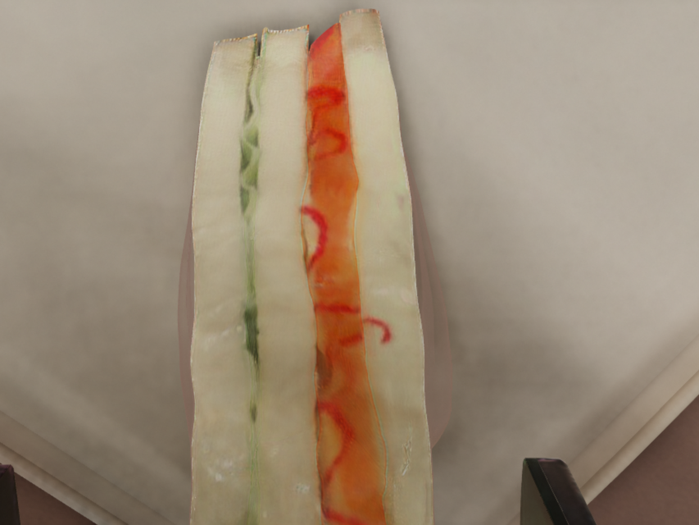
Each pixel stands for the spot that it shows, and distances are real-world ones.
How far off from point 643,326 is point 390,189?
0.106m

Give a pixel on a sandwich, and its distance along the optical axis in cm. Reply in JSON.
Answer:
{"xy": [279, 399], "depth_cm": 17.5}

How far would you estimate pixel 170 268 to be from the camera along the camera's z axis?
252mm

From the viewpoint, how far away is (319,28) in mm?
230

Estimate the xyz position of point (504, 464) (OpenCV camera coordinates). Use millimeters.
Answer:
(49, 64, 274)

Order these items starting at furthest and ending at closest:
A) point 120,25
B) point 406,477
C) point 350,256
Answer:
point 120,25 → point 350,256 → point 406,477

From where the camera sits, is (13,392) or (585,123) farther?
(13,392)

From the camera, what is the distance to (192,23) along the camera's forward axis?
0.229m

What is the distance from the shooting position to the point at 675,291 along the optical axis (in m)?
0.255

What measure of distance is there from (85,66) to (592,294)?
157mm

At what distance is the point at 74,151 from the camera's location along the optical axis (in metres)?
0.240

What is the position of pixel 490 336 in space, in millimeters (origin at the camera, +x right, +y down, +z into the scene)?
(42, 22, 259)

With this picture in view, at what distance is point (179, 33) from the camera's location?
23.0 cm

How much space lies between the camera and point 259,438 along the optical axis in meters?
0.171

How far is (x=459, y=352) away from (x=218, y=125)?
10.2 centimetres

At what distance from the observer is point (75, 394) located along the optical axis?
0.265 metres

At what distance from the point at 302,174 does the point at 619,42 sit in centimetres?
9.7

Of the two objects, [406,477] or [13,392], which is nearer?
[406,477]
